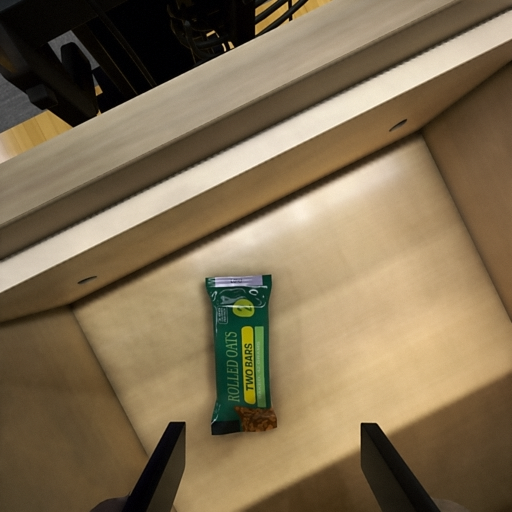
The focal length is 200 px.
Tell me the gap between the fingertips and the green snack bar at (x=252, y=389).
Approximately 58mm.
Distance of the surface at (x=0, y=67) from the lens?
Approximately 150mm.
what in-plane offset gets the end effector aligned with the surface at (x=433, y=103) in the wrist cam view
98mm right / 175mm up.
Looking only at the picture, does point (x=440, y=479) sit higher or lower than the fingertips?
Lower.
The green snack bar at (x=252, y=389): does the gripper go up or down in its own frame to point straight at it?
Down.
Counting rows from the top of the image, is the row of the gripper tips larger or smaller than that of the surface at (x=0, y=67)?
Larger.
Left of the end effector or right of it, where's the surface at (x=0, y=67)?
Left.
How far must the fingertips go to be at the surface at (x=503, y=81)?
Approximately 235mm.
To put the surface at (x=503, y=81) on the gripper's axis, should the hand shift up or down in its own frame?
Up.
